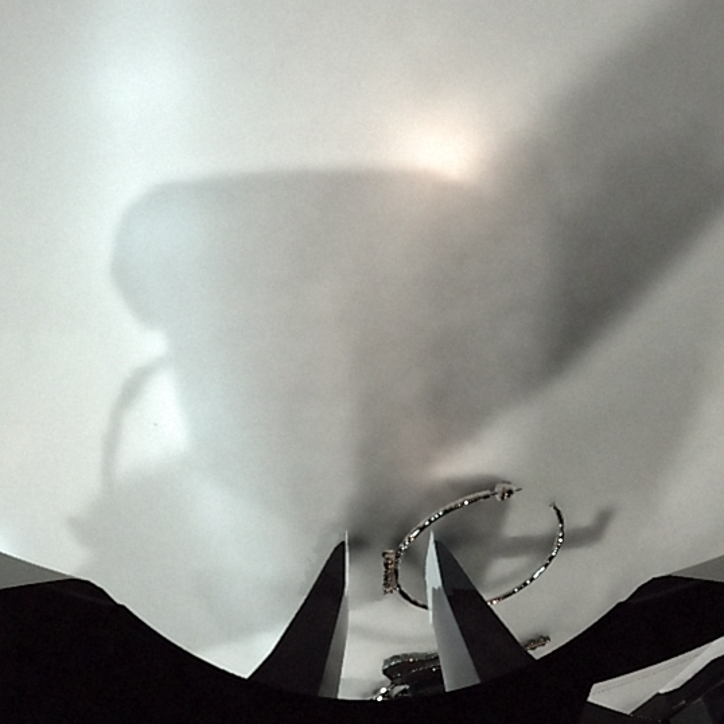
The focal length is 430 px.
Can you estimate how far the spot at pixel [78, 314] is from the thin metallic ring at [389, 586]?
~104 mm
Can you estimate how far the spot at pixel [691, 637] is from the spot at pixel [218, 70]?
~92 mm
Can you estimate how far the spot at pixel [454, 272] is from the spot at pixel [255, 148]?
~45 mm
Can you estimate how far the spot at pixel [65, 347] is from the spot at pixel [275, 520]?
~72 mm
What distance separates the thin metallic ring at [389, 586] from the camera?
~107 mm
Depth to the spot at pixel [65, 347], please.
~89 mm
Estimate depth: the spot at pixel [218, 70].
~63 mm
